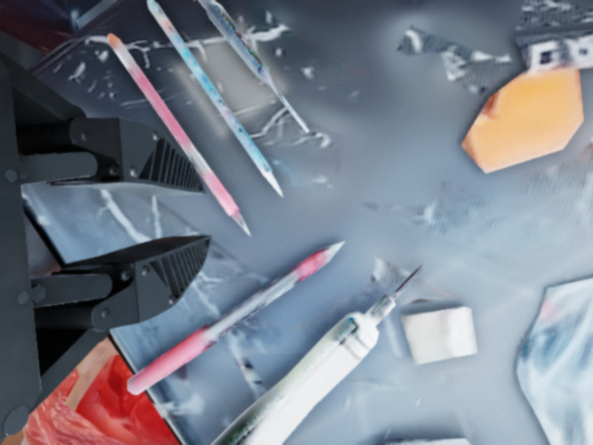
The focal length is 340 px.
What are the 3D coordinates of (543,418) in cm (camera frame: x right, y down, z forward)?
(15.5, 12.3, 20.2)

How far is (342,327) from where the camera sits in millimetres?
203

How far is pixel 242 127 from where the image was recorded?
0.22m

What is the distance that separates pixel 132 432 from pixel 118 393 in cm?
8.4

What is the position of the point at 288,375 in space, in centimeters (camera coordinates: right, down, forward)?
(-0.4, 9.5, 21.0)

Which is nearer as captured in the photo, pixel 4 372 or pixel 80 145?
pixel 4 372

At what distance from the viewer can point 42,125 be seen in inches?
4.08

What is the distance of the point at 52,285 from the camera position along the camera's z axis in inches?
3.61

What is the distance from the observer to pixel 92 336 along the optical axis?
0.350ft

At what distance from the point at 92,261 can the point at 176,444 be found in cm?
81.9

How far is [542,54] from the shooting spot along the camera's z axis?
0.20m

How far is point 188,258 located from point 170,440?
0.79 m

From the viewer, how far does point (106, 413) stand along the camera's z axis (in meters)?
0.74

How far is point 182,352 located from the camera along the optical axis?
8.72 inches

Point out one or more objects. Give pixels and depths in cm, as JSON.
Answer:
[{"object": "flat orange polygon", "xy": [541, 97], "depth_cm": 20.0}, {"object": "small off-white block", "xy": [428, 331], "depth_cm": 20.7}, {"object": "electric screwdriver", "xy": [305, 383], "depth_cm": 20.0}]

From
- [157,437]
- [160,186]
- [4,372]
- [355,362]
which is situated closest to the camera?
[4,372]

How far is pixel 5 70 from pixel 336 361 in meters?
0.19

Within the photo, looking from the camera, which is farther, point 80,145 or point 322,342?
point 322,342
